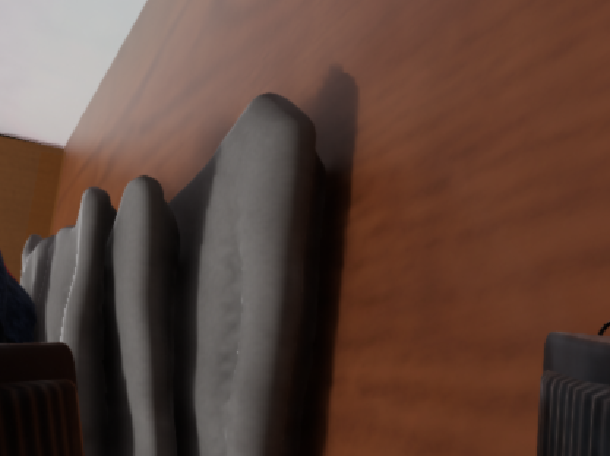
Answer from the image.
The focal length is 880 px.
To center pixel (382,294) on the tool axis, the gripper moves 0.004 m to the right and 0.043 m down.
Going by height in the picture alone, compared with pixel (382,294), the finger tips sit lower.
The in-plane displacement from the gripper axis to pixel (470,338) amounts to 0.024 m to the right and 0.038 m down.
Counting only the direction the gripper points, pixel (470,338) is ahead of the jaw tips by 0.106 m.
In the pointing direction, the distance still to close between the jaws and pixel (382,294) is 0.146 m.
